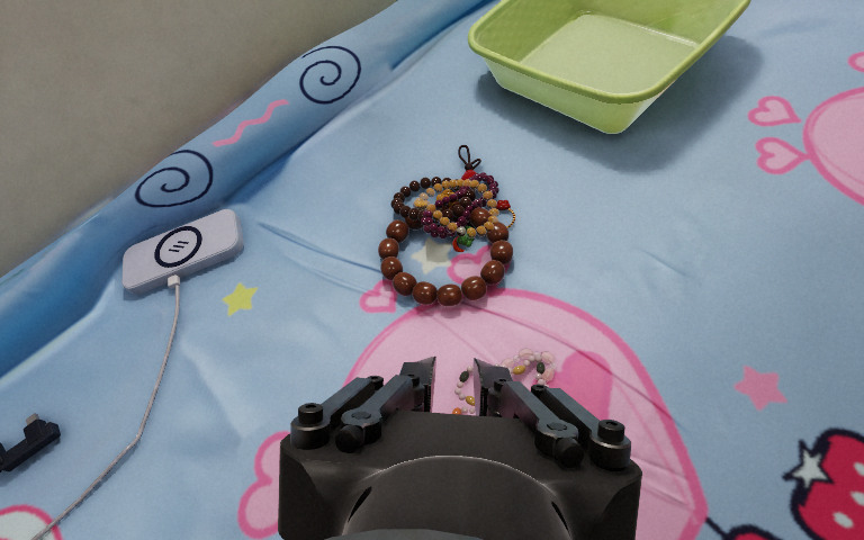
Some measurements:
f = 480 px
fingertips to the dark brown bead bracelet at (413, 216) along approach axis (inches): 6
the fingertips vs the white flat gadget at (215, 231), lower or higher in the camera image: lower
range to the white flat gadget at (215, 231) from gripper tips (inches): 11
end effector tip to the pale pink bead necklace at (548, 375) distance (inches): 4
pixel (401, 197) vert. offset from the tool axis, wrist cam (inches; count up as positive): 4
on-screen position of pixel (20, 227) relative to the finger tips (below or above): above
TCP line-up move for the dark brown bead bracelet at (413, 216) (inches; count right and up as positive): -1, 3
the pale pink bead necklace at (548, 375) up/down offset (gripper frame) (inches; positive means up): -1
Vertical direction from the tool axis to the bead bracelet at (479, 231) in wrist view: up
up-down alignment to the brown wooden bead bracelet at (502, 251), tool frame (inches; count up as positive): 2
